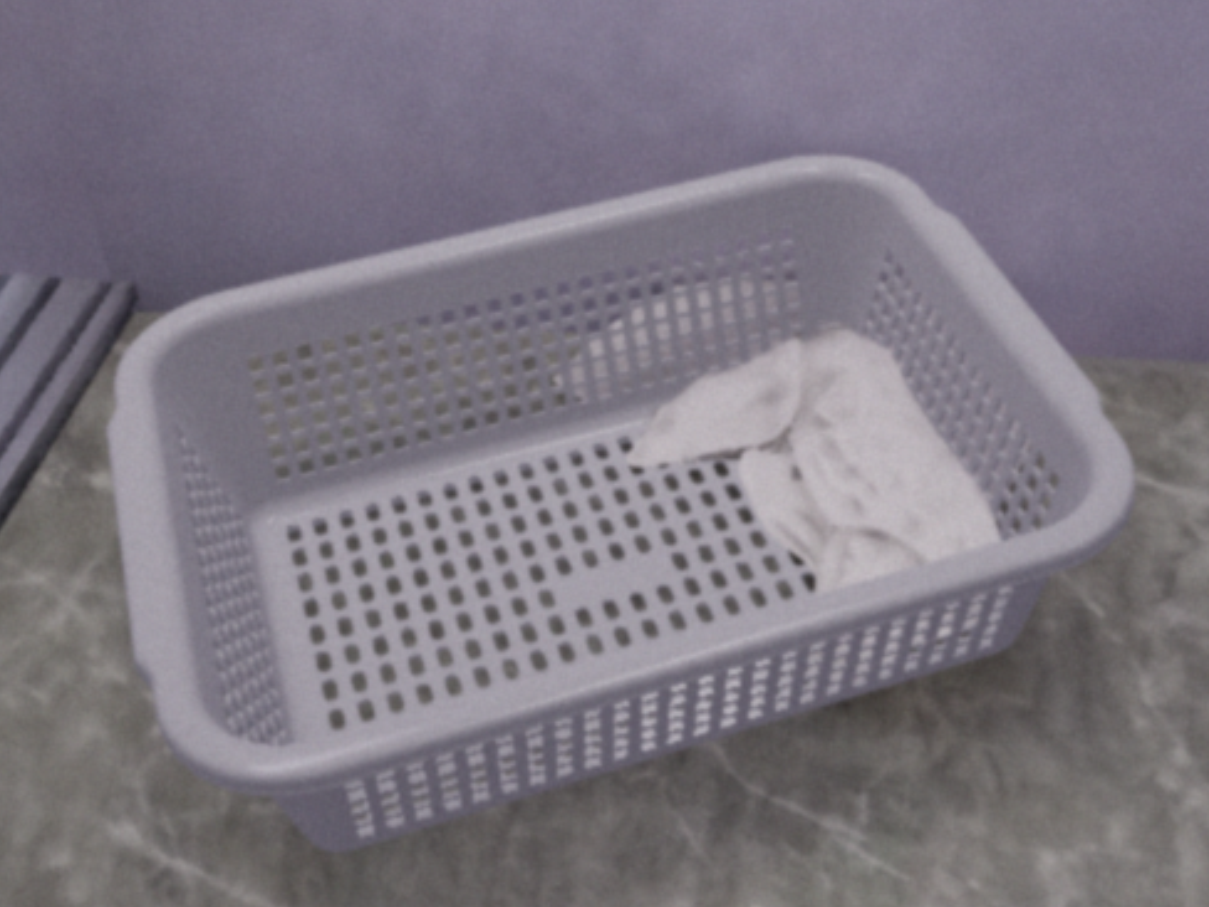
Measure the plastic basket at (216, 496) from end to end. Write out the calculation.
Physical size ≈ 36.6 cm
Edges: (129, 619), (1052, 336)
Size in the image = √((1052 - 129)² + (619 - 336)²) = 965 px
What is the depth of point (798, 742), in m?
0.69
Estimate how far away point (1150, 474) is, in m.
0.80
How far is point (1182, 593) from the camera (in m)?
0.74
